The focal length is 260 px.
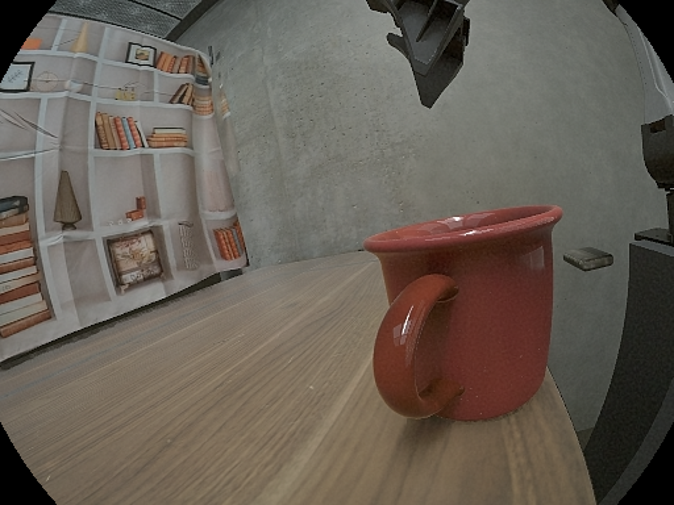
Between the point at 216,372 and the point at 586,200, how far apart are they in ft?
2.978

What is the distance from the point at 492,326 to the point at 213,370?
20.2cm

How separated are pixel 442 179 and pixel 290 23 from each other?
35.41 inches

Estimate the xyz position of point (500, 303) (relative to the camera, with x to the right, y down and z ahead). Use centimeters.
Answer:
(5.3, 1.7, 7.2)

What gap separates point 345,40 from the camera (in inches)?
27.67

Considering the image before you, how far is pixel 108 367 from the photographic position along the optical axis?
0.635ft

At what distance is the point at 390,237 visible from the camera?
139mm

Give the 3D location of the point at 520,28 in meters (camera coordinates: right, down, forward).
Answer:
(0.586, -0.717, 0.452)

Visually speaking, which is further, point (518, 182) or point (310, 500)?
point (518, 182)

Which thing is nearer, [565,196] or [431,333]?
[431,333]

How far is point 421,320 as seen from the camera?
0.200 feet

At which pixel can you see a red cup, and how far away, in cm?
[436,359], 8.7 cm

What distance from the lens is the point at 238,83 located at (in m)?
0.917

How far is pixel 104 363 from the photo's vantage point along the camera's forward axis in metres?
0.204

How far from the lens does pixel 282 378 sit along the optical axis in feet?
0.523

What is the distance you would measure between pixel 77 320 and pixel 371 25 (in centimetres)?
117.3

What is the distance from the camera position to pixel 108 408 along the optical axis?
11.8 centimetres

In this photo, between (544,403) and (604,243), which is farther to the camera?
(604,243)
